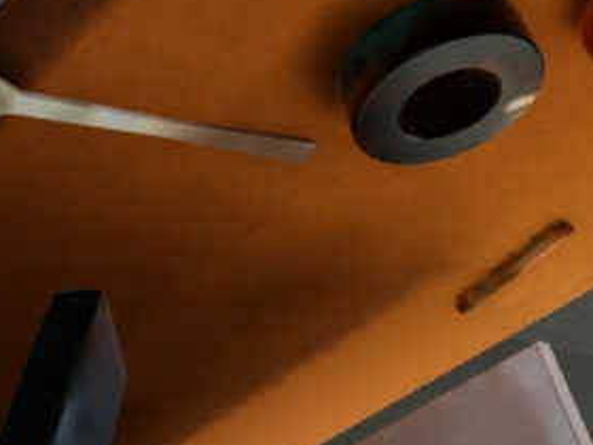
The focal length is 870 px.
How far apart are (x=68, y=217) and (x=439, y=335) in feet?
0.900

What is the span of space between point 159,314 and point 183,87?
15.2cm

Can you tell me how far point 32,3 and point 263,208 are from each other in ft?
0.394

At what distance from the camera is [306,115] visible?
0.294 m

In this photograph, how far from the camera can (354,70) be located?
0.873 feet

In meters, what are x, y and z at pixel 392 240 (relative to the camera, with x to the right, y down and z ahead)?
(0.044, 0.008, 0.392)

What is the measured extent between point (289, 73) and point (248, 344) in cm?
20.7

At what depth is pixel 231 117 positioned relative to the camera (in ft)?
0.934

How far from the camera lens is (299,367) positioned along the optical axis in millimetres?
497

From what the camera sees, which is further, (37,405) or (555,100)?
(555,100)

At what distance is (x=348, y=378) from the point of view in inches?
21.11

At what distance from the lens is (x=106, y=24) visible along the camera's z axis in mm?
236

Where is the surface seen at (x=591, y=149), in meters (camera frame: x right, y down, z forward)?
(0.129, -0.032, 0.369)

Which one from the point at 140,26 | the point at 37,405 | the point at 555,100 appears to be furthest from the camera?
the point at 555,100

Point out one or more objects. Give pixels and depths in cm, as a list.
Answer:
- thin brown rod (543, 246): 43.0 cm

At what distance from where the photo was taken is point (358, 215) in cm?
36.3

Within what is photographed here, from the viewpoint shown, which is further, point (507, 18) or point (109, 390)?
point (507, 18)

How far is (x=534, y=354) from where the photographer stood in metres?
0.429
